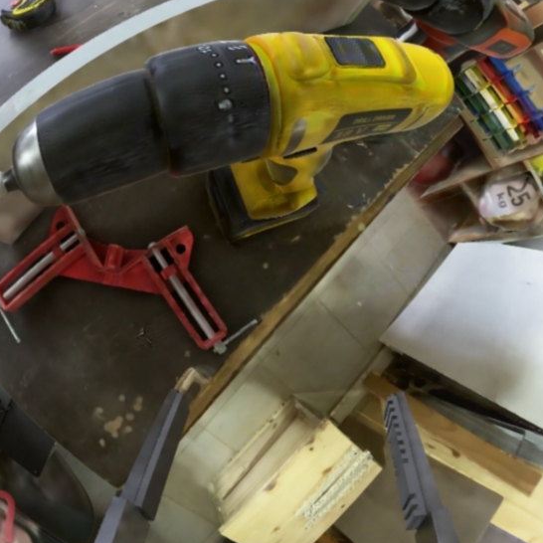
How far back from the lens is the red corner clamp @ (95, 264)? Give it in centimeters. No need to be exact. 22
What is the separation between the fingertips and the yellow cordless drill @ (272, 98)? Give it in centimeters. No need to be exact. 12
Looking down the gripper's axis, how far ahead of the tips is the spot at (271, 22)? Give it in centimeters. No need to be exact. 24
Is the spot at (204, 206) less than 9 centimeters from the gripper's fingertips? No
What lateral offset separates the red corner clamp @ (95, 264) from the gripper's fingertips? Give it in centimeters. No need to be exact. Use signs: + is right. -16
if the hand moves 53 centimeters straight ahead, does it still fall short of the spot at (323, 180) No
Tell me the horizontal and vertical moves to align the end effector with the spot at (271, 22). Give it in centimeters. No need to be exact. Use signs: + is right and down. [-3, -23]
